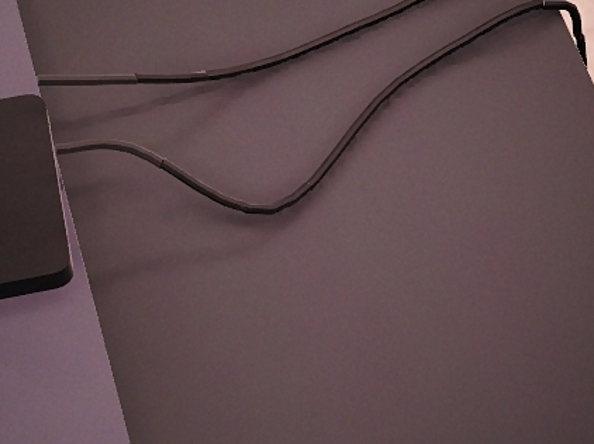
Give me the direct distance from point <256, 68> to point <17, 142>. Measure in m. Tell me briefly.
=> The real-world distance between point <256, 68> and point <17, 142> is approximately 0.111 metres.
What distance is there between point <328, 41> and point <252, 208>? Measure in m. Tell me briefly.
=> The direct distance between point <328, 41> and point <252, 208> works out to 0.106 metres.
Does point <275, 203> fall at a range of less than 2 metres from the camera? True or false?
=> True
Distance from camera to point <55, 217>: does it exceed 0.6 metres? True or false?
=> True
